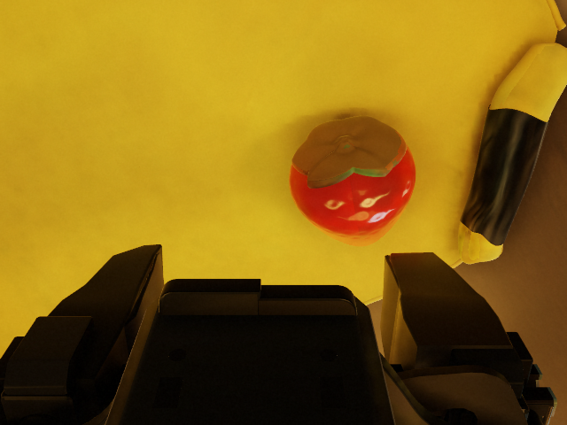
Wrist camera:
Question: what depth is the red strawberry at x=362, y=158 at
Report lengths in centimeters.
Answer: 17.0 cm

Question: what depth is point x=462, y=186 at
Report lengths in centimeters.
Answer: 20.9 cm

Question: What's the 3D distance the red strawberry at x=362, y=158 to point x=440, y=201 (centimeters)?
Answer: 5.7 cm

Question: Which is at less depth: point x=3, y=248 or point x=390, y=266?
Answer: point x=390, y=266

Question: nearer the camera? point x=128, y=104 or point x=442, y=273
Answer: point x=442, y=273

